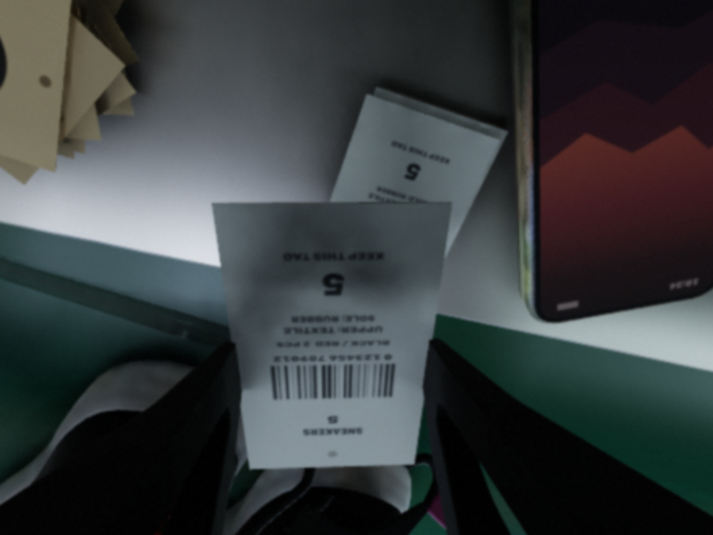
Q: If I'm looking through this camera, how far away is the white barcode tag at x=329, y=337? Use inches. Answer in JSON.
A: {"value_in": 4.3}
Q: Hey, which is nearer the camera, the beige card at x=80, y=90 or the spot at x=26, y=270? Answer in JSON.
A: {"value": "beige card at x=80, y=90"}
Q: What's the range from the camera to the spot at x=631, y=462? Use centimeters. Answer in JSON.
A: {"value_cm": 29.3}
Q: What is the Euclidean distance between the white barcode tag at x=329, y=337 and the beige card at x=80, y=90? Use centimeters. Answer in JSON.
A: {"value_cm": 9.0}
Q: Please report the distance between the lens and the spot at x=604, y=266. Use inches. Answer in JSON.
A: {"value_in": 6.8}
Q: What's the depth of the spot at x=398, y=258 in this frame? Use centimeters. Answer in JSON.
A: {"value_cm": 9.8}
